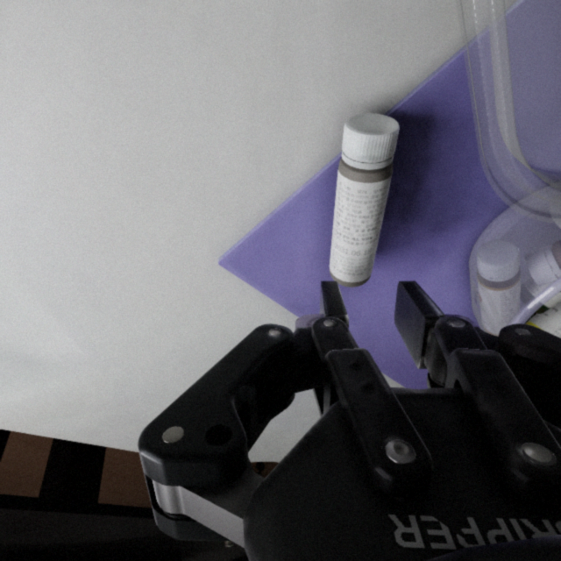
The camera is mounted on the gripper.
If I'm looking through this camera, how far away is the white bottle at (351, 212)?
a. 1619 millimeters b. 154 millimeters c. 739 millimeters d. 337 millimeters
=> b
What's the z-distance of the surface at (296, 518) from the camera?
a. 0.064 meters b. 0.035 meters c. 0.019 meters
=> a
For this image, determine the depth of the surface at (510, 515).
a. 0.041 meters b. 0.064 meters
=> b
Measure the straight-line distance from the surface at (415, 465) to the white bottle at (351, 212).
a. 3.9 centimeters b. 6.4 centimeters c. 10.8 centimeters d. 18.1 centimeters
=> c
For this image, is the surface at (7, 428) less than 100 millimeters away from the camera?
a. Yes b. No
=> b
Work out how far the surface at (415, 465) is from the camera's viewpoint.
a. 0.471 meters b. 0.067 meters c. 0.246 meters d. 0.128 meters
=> b
